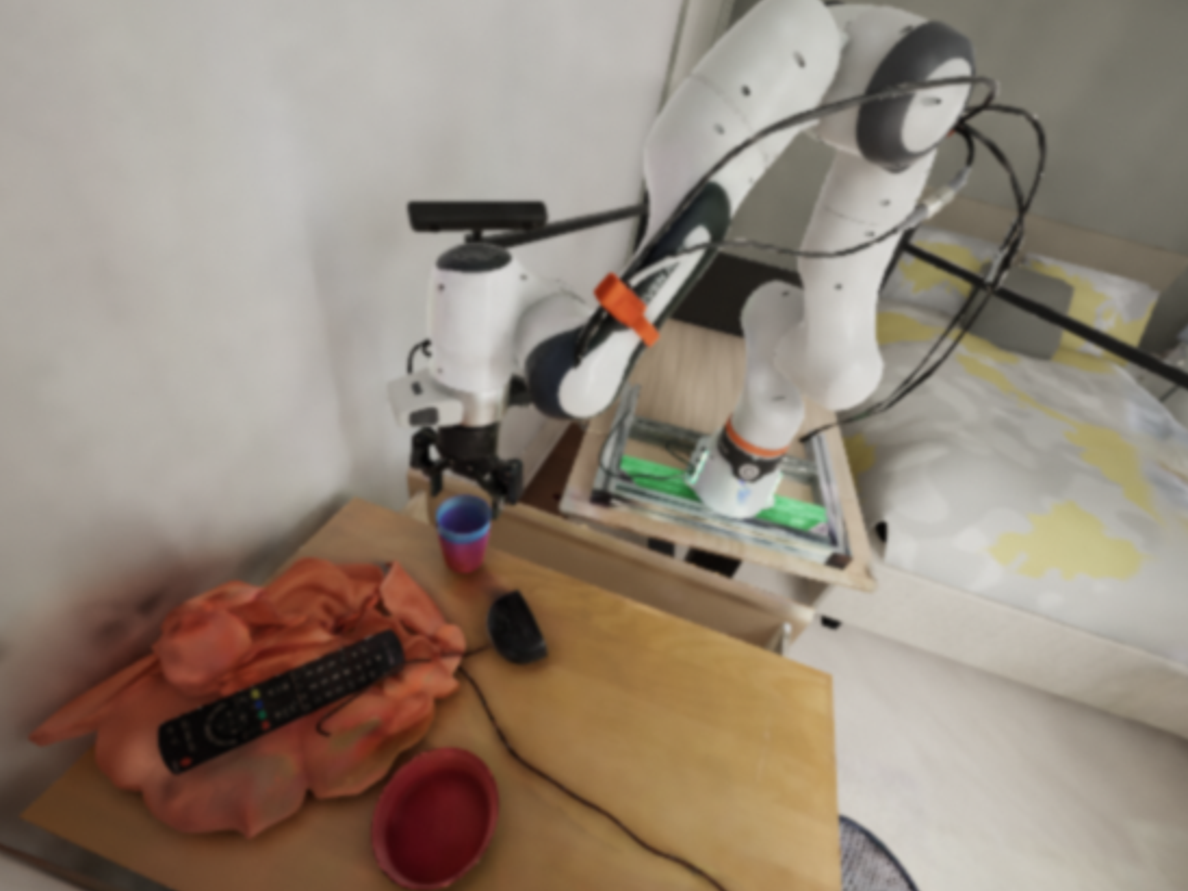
- How wide do my fingers need to spread to hold the red bowl at [436, 807]? Roughly is fine.
- Approx. 12 cm
- In three-dimensional space, how far apart are the blue cup at [465, 519] and the red bowl at [436, 807]? Roughly is fine.
- Approx. 37 cm
